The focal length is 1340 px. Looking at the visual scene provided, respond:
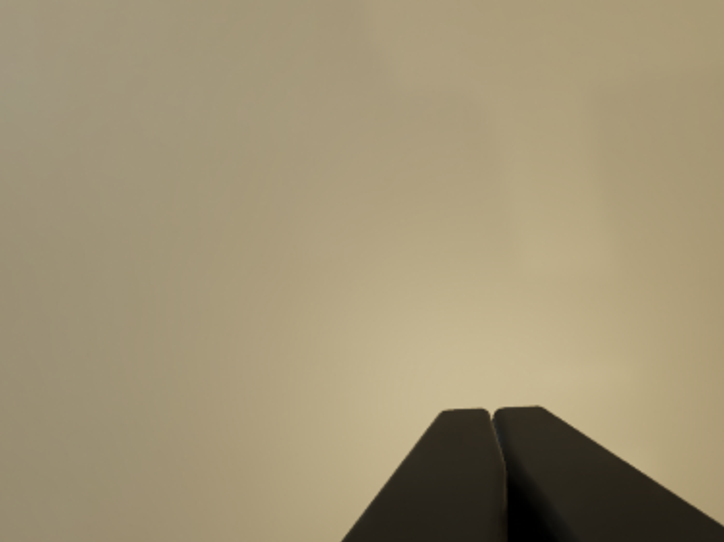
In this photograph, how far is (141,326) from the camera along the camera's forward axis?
0.221m

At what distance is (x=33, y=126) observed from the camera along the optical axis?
0.769 feet

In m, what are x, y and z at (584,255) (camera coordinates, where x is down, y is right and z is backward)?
(-0.003, 0.037, -0.224)

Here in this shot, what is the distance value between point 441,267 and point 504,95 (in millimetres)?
34

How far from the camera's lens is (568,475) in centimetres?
9.3

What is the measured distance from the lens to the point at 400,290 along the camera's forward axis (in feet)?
0.729

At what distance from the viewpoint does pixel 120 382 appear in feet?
0.715

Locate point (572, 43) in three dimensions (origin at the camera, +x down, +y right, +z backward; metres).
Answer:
(-0.040, 0.037, -0.237)

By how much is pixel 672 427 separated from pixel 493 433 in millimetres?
118

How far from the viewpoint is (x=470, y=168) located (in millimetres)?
230

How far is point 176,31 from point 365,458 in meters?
0.085

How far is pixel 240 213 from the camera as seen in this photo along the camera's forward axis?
22.8 centimetres

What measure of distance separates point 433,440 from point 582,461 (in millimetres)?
12

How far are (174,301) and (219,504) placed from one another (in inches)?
1.37

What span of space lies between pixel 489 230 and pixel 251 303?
0.136 feet

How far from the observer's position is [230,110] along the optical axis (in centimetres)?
23.4

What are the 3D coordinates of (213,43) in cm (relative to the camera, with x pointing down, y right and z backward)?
(-4.1, -2.7, -23.9)

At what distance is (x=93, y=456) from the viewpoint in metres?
0.214
